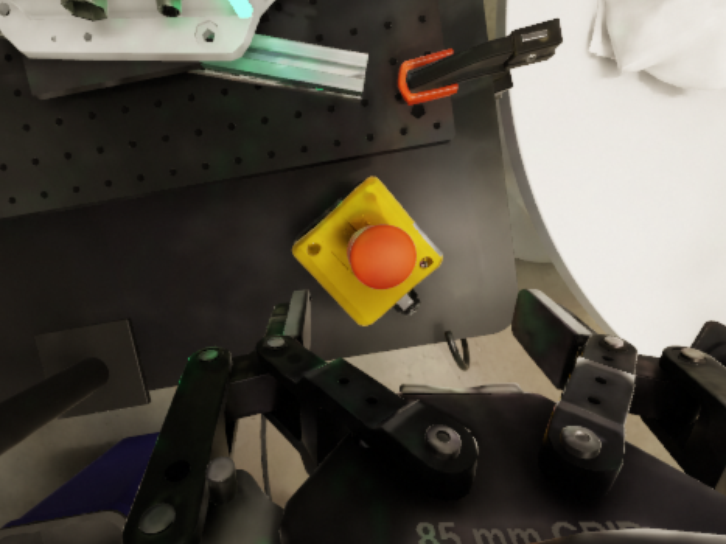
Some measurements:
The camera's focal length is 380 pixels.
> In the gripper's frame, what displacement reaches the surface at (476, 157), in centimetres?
8.2 cm to the right, 4.3 cm up, 16.2 cm forward
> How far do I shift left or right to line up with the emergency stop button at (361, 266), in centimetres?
1.7 cm to the left
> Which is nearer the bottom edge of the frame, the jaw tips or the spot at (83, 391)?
the spot at (83, 391)
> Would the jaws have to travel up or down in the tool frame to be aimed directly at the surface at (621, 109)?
up
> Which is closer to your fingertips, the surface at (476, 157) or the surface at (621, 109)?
the surface at (476, 157)
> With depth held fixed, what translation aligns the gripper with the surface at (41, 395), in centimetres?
22.4 cm to the left, 9.6 cm down
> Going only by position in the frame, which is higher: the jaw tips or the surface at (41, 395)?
the jaw tips
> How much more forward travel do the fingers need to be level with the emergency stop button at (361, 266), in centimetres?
~4.2 cm
